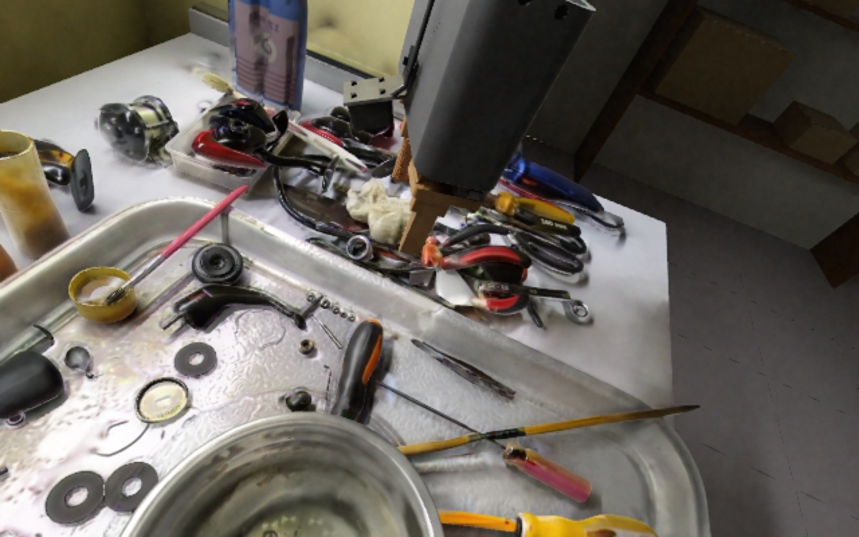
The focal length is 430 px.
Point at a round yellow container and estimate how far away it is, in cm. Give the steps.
Pixel: (83, 296)
Edges: (95, 267), (109, 321)
Apparent size = √((109 - 95)² + (321 - 267)²) = 56 px
True size ≈ 3.7 cm
Distance from the camera = focal length · true size / apparent size = 430 · 3.7 / 56 = 28.4 cm
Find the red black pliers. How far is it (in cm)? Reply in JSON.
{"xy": [450, 285], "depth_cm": 36.8}
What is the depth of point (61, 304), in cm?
27.3
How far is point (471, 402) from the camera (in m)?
0.313
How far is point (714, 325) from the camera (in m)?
1.730
